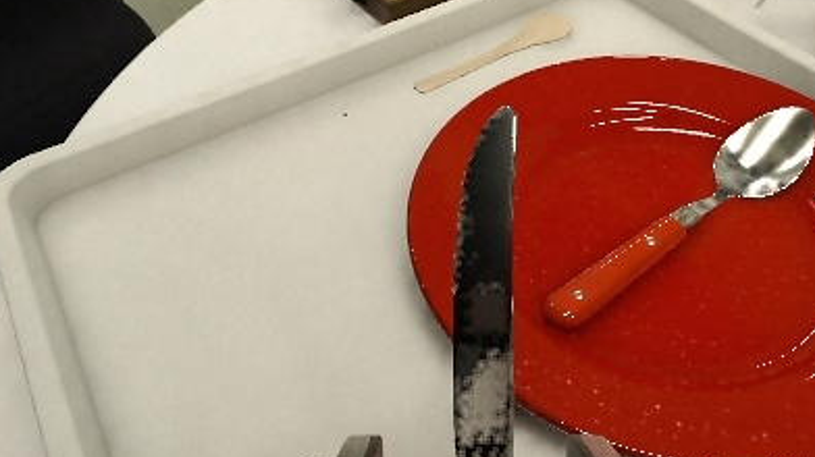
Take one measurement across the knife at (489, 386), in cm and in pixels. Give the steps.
Actual size ≈ 1.6 cm
Opposite edges: (453, 386), (513, 386)
Size in the image = 513 − 453 = 60 px
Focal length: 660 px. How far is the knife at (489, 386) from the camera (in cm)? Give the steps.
Depth = focal length × actual size ÷ size in the image = 660 × 1.6 ÷ 60 = 17.6 cm
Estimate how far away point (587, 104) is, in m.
0.39
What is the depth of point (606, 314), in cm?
30.8
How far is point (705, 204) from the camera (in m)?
0.34
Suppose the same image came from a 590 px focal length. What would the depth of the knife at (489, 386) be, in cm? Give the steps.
Depth = focal length × actual size ÷ size in the image = 590 × 1.6 ÷ 60 = 15.7 cm
